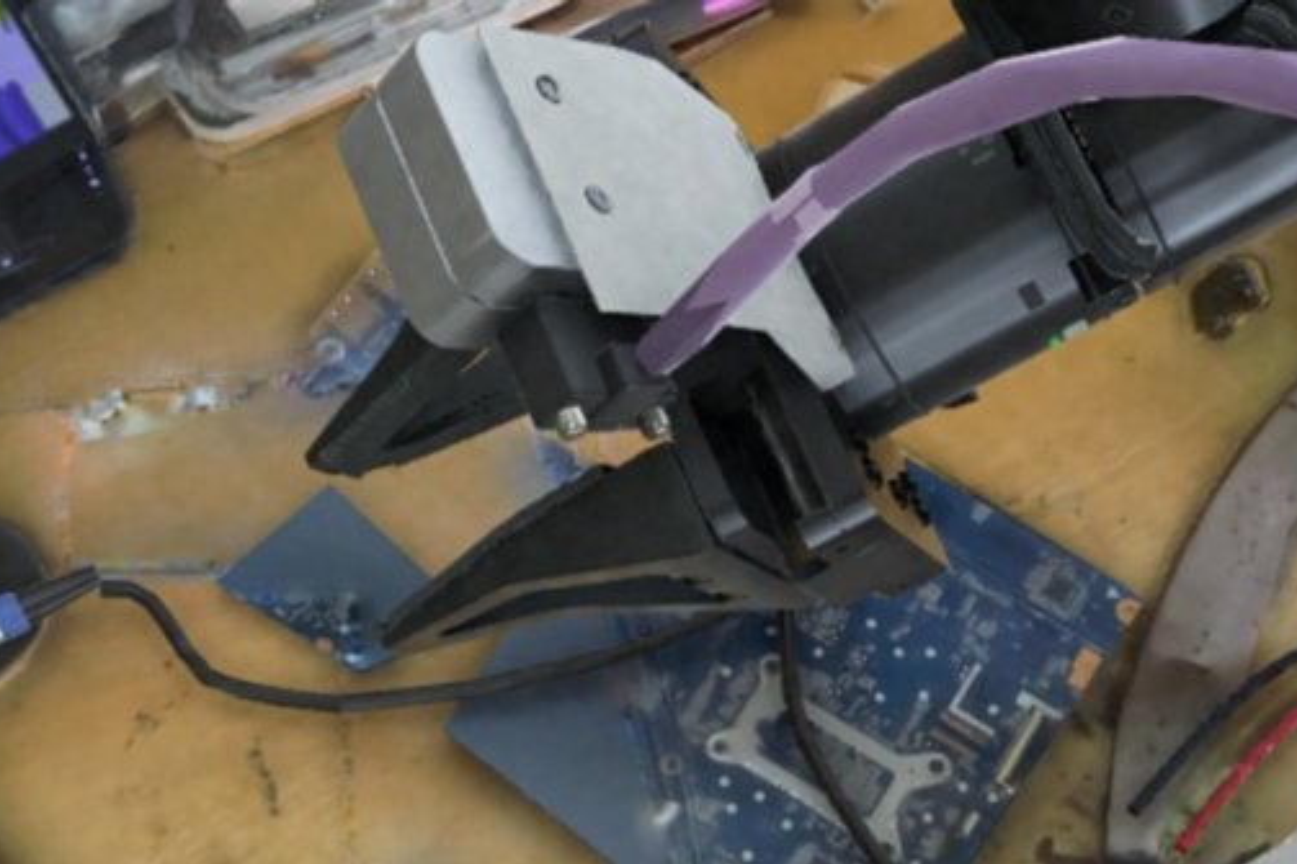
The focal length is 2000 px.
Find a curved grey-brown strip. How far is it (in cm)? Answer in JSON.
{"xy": [1218, 553], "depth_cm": 58.6}
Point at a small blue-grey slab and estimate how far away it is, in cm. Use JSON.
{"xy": [321, 568], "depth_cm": 55.4}
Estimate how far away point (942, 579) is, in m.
0.57
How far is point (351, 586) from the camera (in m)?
0.55
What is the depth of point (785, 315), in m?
0.32
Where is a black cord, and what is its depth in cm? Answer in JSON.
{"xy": [790, 689], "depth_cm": 54.3}
